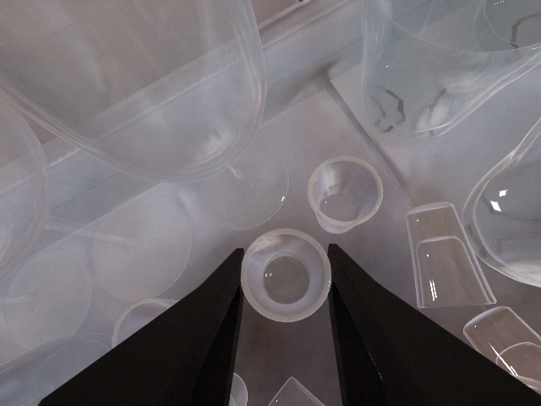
Which is the more distant of pixel (x=407, y=294) and the small clear glass located at (x=281, y=269)?
Pixel (x=407, y=294)
what is distance of the wine glass located at (x=57, y=299) to the camera
In meters, please. No need to be exact.
0.19 m
How far away from the viewer does pixel (x=422, y=171) sit? In meters, please. No need to be exact.
0.18 m
